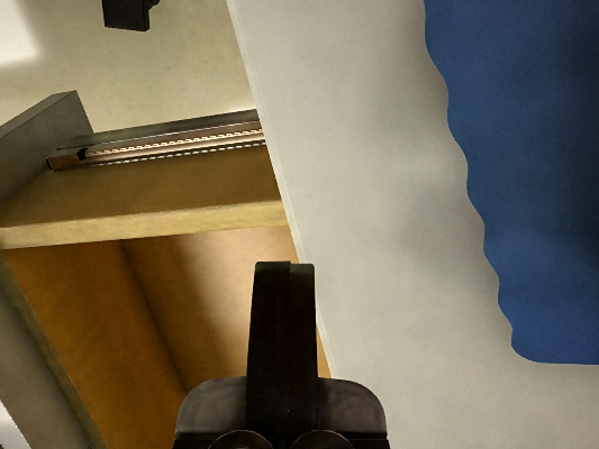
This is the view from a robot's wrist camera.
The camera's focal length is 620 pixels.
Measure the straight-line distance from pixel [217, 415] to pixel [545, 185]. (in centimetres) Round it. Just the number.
7
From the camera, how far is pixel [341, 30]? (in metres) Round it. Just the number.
0.14
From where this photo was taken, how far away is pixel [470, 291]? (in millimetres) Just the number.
169
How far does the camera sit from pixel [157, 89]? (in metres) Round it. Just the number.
1.13
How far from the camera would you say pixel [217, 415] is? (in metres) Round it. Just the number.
0.11
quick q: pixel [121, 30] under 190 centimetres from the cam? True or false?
True.
